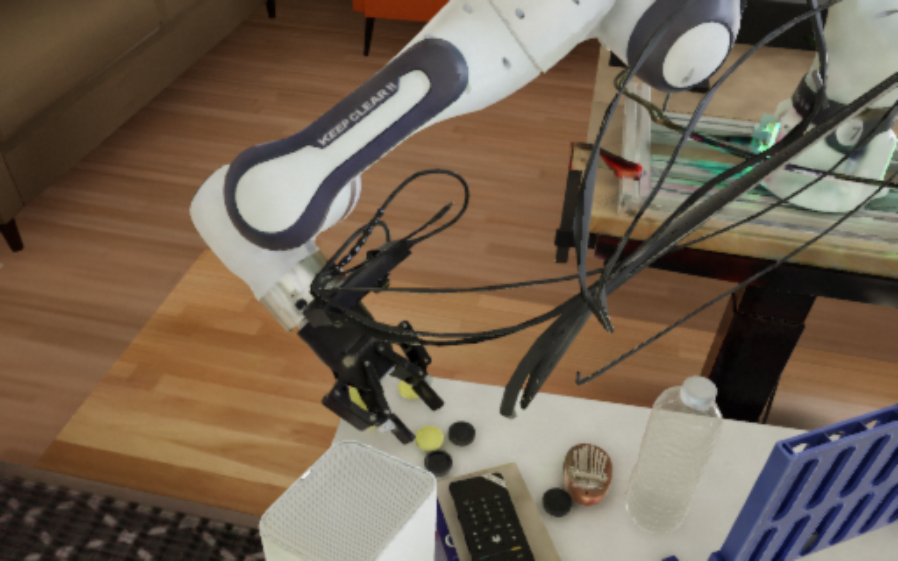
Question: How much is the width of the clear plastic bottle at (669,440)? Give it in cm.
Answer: 6.0

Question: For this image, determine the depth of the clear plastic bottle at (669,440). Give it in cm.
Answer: 64.5

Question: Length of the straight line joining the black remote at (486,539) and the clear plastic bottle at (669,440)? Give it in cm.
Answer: 19.2

